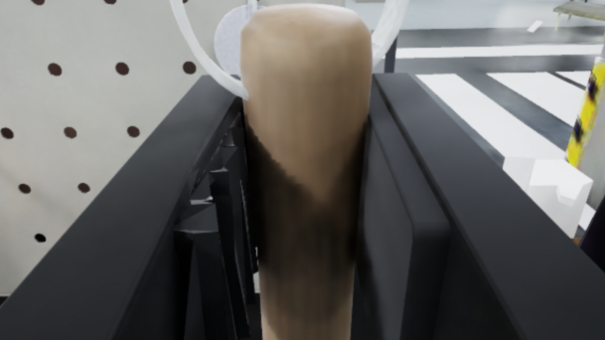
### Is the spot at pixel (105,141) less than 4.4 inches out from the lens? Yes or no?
No.

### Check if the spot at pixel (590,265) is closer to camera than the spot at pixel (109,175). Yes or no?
Yes.

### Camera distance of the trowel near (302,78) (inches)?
2.1 inches.

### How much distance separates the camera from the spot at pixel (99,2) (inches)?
7.1 inches.

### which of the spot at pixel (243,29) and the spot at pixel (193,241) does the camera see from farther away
The spot at pixel (243,29).

